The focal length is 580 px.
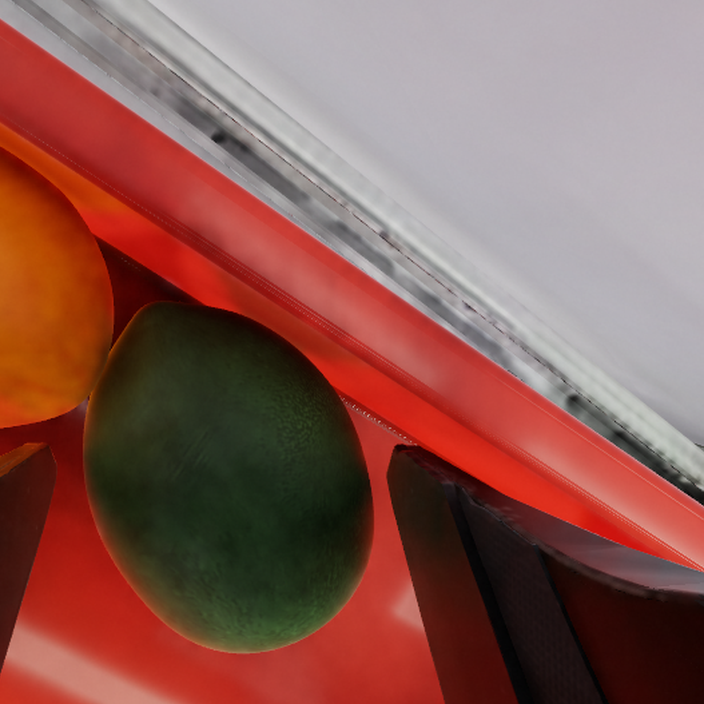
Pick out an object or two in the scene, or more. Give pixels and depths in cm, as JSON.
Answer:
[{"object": "dark green fruit", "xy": [250, 445], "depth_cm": 11.2}]

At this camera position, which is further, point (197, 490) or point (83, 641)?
point (83, 641)

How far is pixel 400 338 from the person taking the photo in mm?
111

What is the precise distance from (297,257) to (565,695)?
0.243 feet

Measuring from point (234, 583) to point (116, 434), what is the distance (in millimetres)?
38

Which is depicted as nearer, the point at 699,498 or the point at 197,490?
the point at 197,490

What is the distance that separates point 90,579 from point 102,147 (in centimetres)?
13.6

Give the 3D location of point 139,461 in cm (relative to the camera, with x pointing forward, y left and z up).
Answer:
(11.0, 4.3, -2.2)

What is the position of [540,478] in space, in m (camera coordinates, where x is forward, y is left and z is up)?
(0.132, -0.036, -0.026)

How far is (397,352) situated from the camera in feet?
0.364

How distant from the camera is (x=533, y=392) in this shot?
12.4cm

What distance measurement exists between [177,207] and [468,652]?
0.092m

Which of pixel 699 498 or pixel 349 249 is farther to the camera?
pixel 699 498

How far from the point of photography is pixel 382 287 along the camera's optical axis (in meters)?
0.109

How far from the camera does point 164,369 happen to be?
11.3cm

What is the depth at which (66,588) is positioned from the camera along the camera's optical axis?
0.163 meters

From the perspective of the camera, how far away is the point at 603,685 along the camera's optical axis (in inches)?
3.11

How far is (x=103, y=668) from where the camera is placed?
171mm
